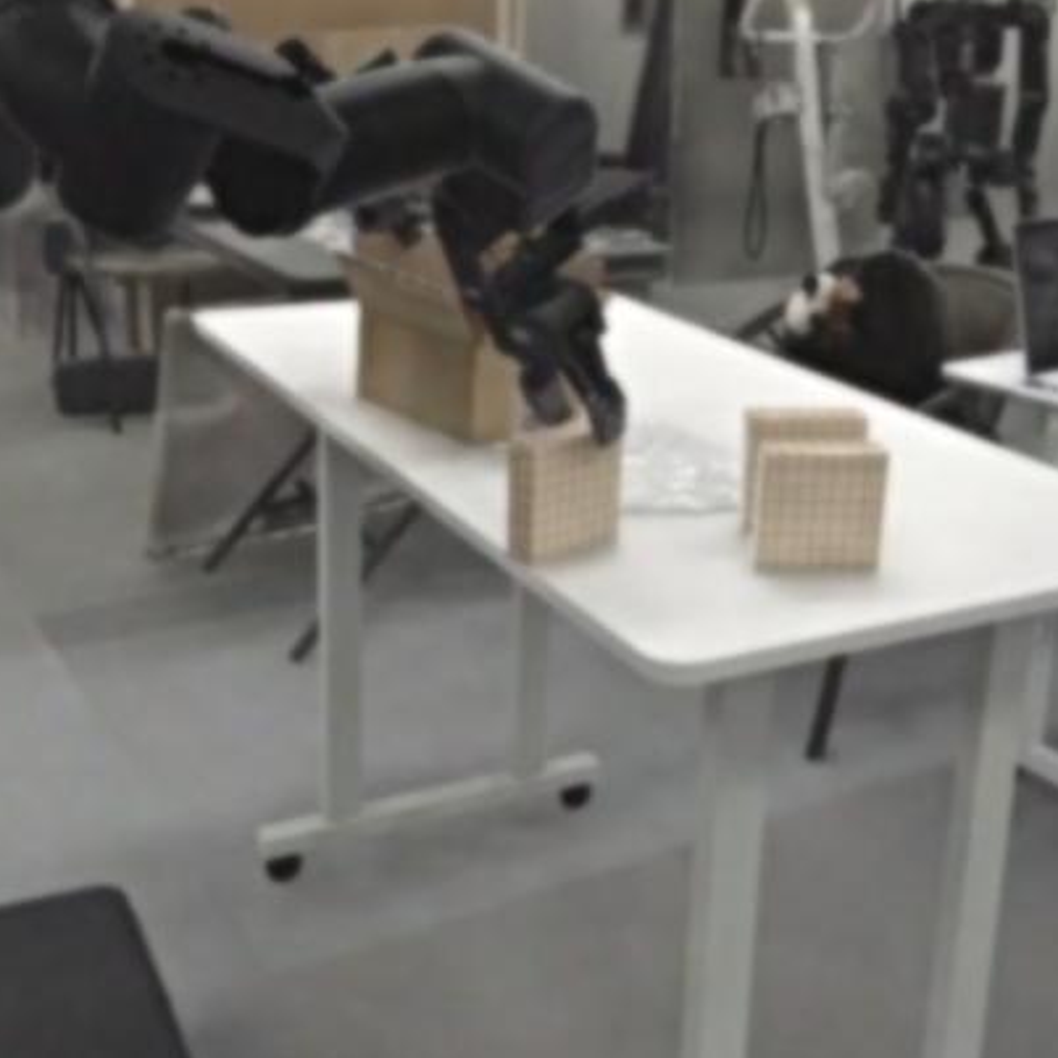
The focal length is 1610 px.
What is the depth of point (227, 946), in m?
2.103
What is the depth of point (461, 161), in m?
1.061
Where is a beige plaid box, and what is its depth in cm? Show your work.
Location: (564, 501)
Endpoints: (565, 423), (565, 557)
Size in the image = 557 − 423 = 134 px
Real size ≈ 10.8 cm
Depth = focal length × real size ÷ size in the image = 1610 × 10.8 ÷ 134 = 129.8 cm
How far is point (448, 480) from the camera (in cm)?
147.9
